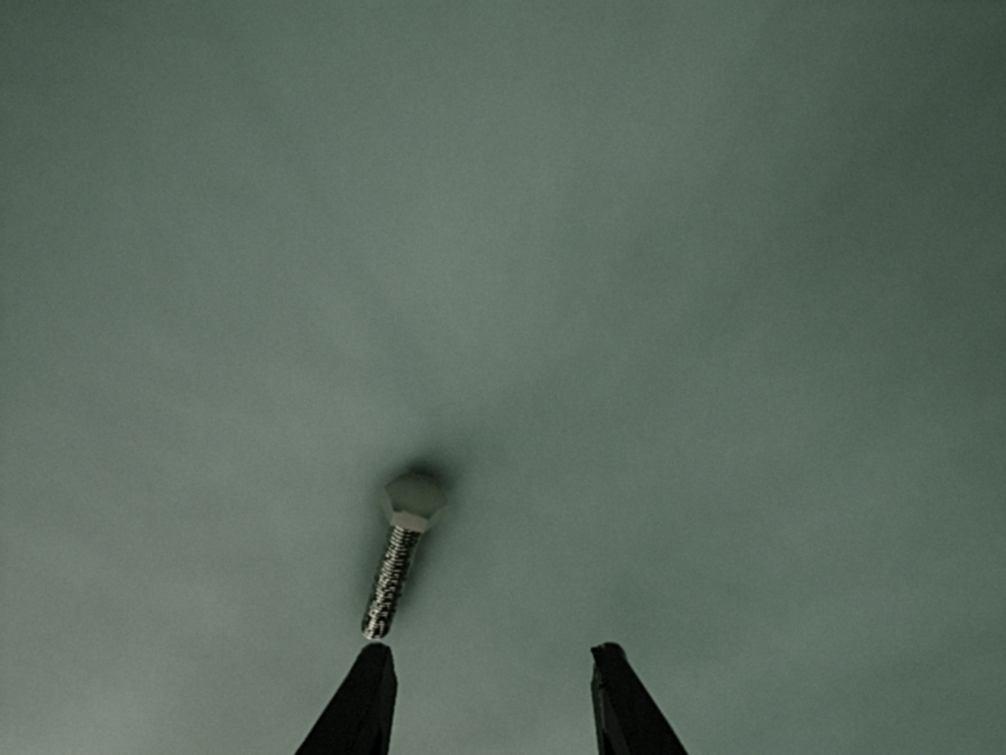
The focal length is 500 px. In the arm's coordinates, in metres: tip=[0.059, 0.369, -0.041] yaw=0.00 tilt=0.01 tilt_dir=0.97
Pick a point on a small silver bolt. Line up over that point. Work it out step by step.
Small silver bolt: at (413, 500)
Spot straight below the gripper: (496, 499)
Error right in the picture ≈ -0.022 m
Error up in the picture ≈ 0.009 m
Picture right, in the arm's axes = (cos(yaw), sin(yaw)) = (cos(0.00), sin(0.00)) = (1.000, 0.000)
Picture up, in the arm's axes = (-sin(yaw), cos(yaw)) = (0.000, 1.000)
Move = error right · picture right + error up · picture up = -0.022 · (1.000, 0.000) + 0.009 · (0.000, 1.000) = (-0.022, 0.009) m
New position = tip + move = (0.059, 0.369) + (-0.022, 0.009) = (0.037, 0.378) m
Distance to move = √((-0.022)² + 0.009²) = 0.024 m
Already lined up (within 0.02 m)? 0.024 ≥ 0.02, so no
